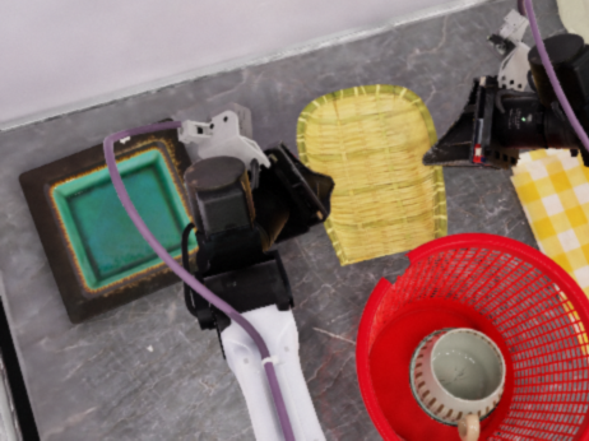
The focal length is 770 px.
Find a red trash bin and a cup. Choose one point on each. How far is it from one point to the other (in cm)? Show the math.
Red trash bin: at (393, 395), depth: about 94.6 cm
Cup: at (451, 365), depth: about 92.7 cm
Offset in the image plane: about 8.1 cm
Depth offset = 94.6 - 92.7 = 1.9 cm
Straight-line distance = sqrt(offset in the image plane^2 + depth offset^2) = sqrt(8.1^2 + 1.9^2) = 8.3 cm
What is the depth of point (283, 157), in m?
0.79
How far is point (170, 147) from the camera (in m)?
0.99
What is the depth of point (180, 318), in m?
0.95
